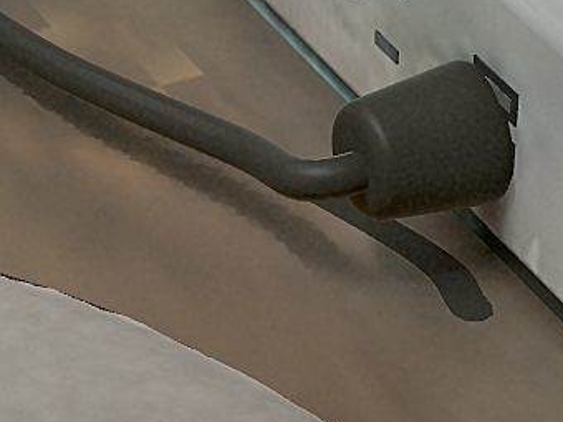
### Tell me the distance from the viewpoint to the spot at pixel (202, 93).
22.4 in

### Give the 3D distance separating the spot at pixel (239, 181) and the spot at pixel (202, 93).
1.1 in

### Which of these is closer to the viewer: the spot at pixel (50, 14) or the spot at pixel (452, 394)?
The spot at pixel (452, 394)

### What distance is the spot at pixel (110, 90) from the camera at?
21.5 in

